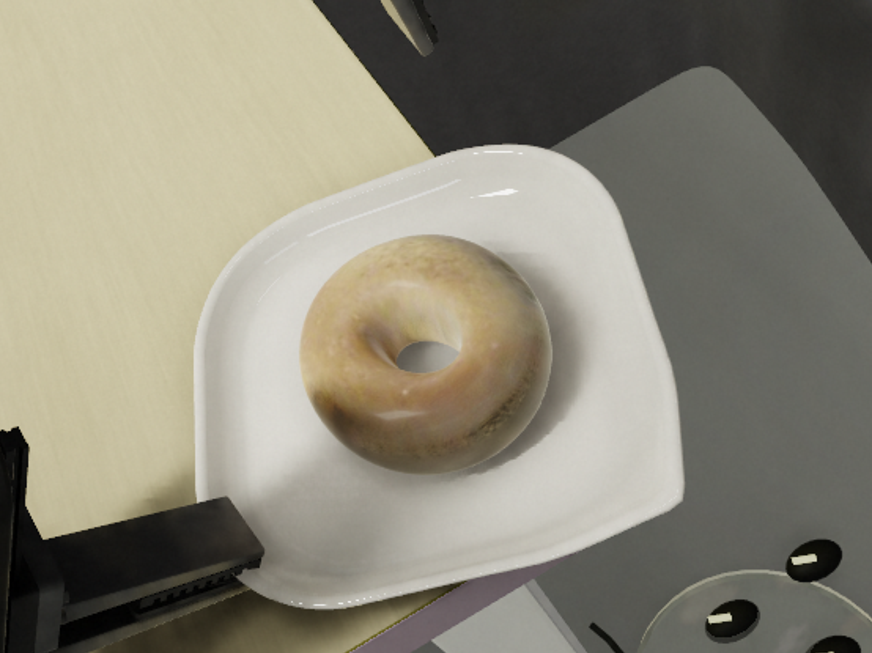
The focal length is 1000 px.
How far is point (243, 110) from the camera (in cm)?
42.9
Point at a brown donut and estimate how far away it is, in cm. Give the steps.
Location: (454, 304)
Edge pixels: (307, 394), (544, 315)
Size in the image = √((544 − 307)² + (394 − 315)²) = 250 px
Physical size ≈ 7.2 cm
Depth = focal length × physical size / size in the image = 1000 × 7.2 / 250 = 28.8 cm
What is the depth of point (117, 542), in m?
0.275
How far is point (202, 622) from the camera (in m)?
0.312
